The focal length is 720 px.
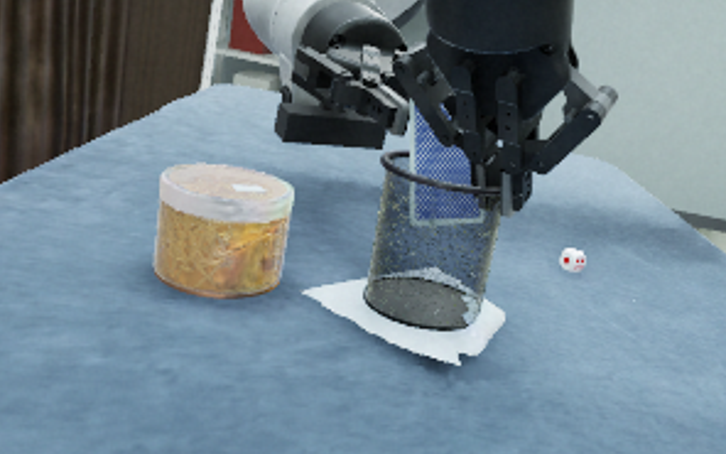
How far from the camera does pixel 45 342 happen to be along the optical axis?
38.5 centimetres

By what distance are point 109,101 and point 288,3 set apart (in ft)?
2.63

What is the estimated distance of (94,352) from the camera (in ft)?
1.25

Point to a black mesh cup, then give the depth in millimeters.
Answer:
[415,219], 436 millimeters

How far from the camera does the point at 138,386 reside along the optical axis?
358 mm

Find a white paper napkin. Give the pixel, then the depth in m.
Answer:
[347,303], 0.478 m

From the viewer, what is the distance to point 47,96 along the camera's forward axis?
1.22m

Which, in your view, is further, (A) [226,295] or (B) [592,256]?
(B) [592,256]

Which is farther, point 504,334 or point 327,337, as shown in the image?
point 504,334

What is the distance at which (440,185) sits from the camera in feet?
1.38

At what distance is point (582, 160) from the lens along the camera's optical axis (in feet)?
3.95

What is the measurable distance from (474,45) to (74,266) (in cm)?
28.9

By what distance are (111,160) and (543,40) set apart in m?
0.49

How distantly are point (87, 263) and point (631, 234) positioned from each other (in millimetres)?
564

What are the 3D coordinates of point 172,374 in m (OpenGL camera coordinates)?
(-0.092, -0.073, -0.372)

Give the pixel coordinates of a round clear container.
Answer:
[185, 266]

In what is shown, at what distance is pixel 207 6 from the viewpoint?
4.660ft

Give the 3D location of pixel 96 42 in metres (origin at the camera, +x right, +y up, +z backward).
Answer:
(-0.428, 0.301, -1.257)

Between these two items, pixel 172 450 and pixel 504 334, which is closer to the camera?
pixel 172 450

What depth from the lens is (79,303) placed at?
43.0 centimetres
